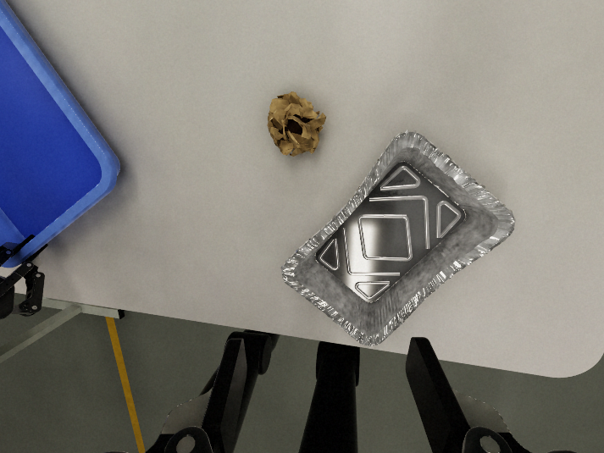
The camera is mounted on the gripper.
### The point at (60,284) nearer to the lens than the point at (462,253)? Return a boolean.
False

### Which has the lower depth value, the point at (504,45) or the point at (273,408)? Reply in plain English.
The point at (504,45) is closer.

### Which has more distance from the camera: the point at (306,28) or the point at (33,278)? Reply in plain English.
The point at (33,278) is further away.

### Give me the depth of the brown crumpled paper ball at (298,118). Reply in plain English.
317 mm, roughly.

